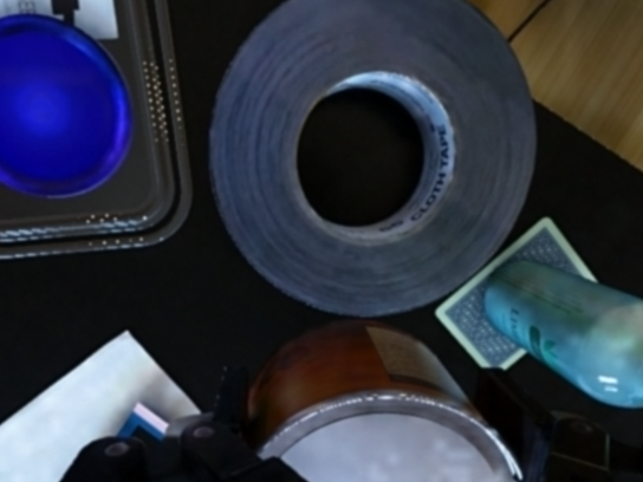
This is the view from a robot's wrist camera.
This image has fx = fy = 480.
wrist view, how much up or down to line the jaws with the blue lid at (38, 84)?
11.1 cm up

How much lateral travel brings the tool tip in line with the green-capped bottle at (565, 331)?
9.8 cm right

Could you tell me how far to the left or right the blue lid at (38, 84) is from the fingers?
14.8 cm left

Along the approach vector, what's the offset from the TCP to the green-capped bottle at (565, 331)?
~4.1 cm

